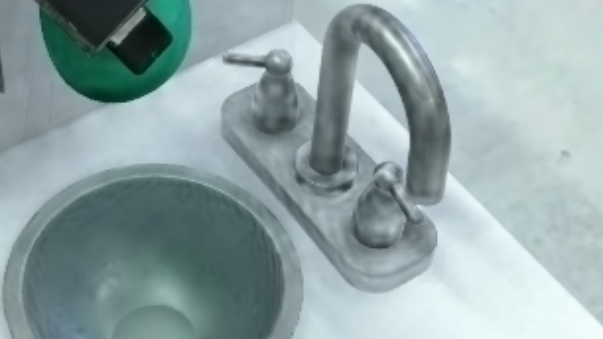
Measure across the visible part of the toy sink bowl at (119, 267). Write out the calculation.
Real size ≈ 16.5 cm
Edge pixels: (1, 290), (303, 290)
Size in the image = 303 - 1 = 302 px
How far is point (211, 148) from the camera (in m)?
0.735
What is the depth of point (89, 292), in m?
0.721
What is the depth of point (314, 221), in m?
0.676
